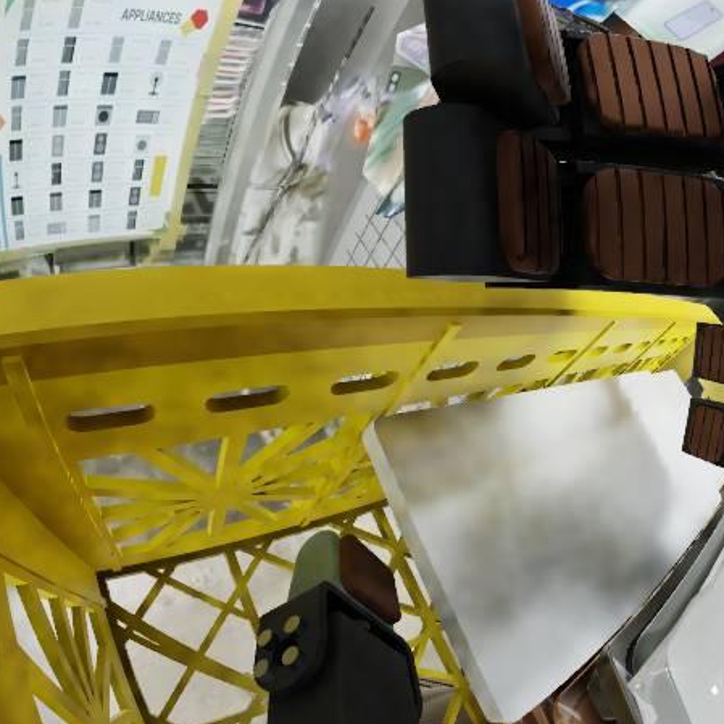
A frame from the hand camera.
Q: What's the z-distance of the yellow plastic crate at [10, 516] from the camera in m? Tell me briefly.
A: The camera is 0.057m from the yellow plastic crate at [10, 516].
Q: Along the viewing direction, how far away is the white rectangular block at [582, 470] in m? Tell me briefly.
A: Somewhere near 0.114m.
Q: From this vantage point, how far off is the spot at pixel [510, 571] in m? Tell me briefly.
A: 0.084m, roughly.
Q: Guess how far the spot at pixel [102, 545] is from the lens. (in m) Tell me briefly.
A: Roughly 0.094m from the viewpoint.
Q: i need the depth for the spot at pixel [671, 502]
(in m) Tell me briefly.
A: Roughly 0.124m from the viewpoint.
